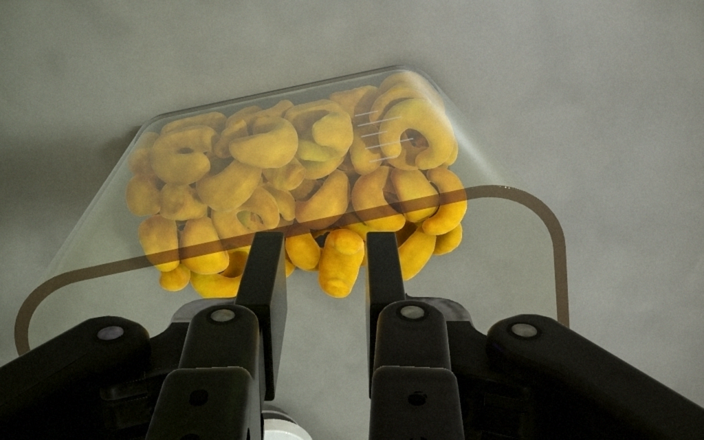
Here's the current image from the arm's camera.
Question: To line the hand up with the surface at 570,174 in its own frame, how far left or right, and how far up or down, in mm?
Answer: Right 118 mm, then down 39 mm.

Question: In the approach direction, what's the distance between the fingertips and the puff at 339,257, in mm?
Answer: Approximately 144 mm.

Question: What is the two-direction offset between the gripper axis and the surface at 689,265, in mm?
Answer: Right 195 mm, then down 97 mm.

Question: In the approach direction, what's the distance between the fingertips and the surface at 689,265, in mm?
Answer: Approximately 201 mm.

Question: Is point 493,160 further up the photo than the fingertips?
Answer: Yes.

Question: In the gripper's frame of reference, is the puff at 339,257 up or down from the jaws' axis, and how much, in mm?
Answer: Down 65 mm.

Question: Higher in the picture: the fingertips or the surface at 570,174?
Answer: The surface at 570,174.

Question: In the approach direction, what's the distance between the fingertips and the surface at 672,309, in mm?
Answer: Approximately 203 mm.

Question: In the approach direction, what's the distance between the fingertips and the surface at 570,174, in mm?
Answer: Approximately 189 mm.

